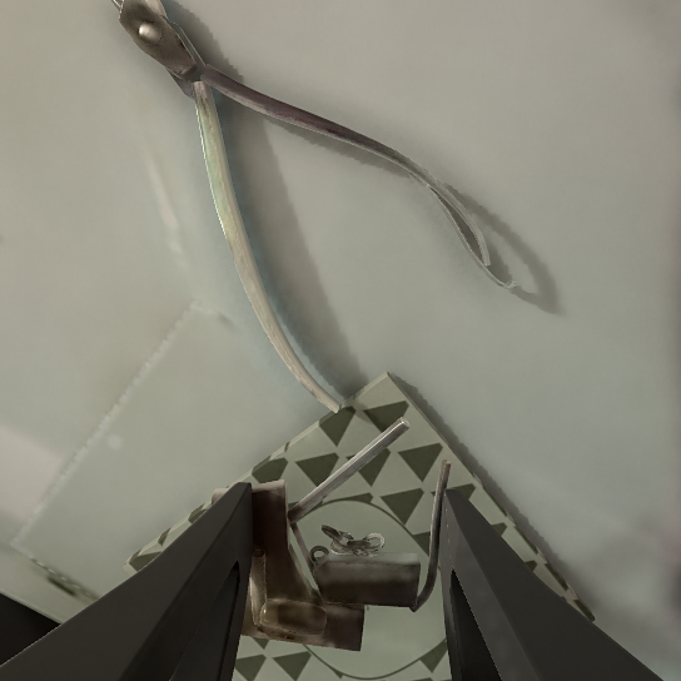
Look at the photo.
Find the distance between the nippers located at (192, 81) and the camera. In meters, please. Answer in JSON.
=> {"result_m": 0.118}
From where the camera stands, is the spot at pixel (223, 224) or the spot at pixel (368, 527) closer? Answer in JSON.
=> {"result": "spot at pixel (223, 224)"}
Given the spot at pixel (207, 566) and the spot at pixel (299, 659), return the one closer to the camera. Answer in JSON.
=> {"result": "spot at pixel (207, 566)"}
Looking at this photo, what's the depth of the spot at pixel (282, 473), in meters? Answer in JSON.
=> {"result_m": 0.143}
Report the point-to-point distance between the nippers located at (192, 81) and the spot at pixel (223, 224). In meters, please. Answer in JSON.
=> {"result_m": 0.031}
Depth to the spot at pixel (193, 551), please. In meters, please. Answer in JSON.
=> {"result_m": 0.079}
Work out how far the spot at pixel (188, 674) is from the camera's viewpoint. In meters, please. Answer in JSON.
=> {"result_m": 0.088}
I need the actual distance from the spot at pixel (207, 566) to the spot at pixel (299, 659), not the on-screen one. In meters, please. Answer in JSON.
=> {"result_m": 0.101}
